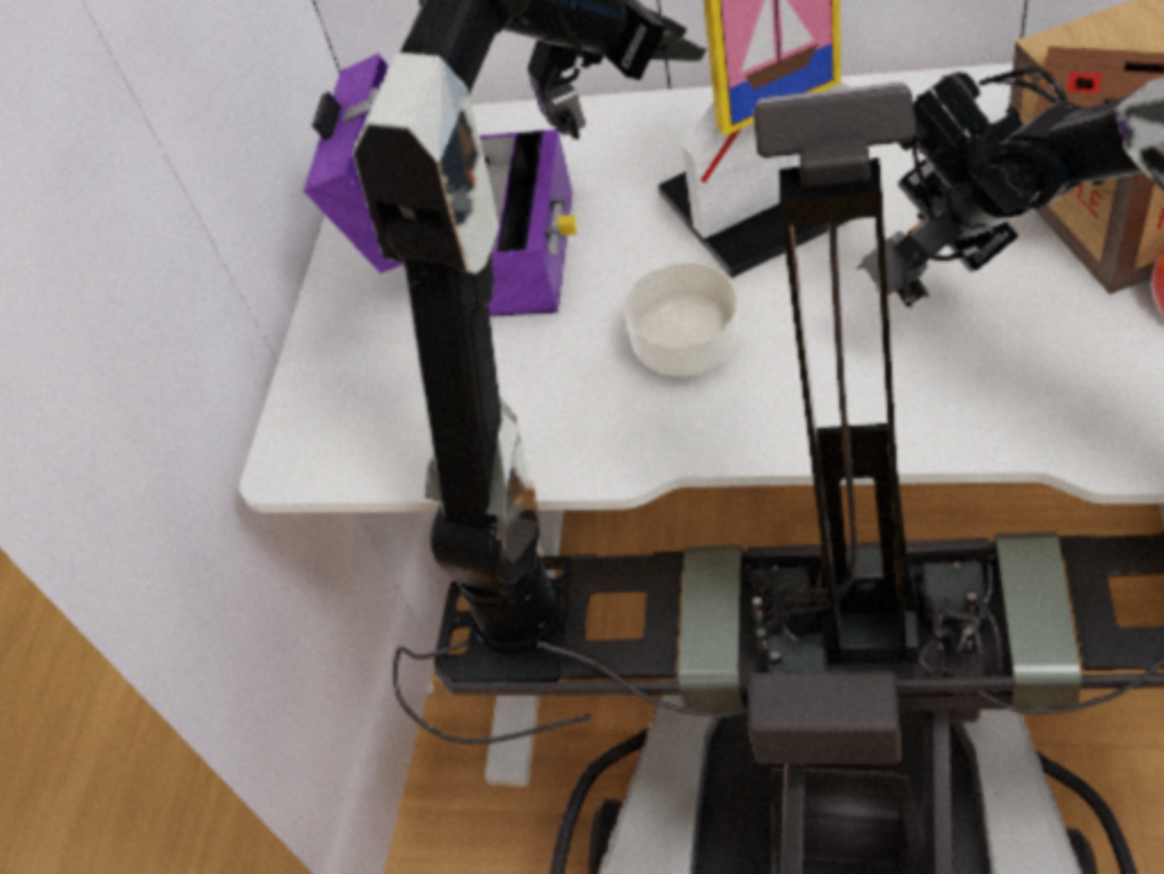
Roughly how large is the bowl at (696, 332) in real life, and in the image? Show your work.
Physical size ≈ 11.7 cm
Edges: (624, 318), (738, 318)
Apparent size = 738 - 624 = 114 px
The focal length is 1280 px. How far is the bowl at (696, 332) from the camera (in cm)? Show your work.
Depth = focal length * physical size / apparent size = 1280 * 11.7 / 114 = 131.4 cm
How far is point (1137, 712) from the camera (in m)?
1.692
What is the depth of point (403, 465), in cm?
124.5
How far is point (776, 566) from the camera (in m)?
1.212
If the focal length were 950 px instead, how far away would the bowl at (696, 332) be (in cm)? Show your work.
Depth = focal length * physical size / apparent size = 950 * 11.7 / 114 = 97.5 cm
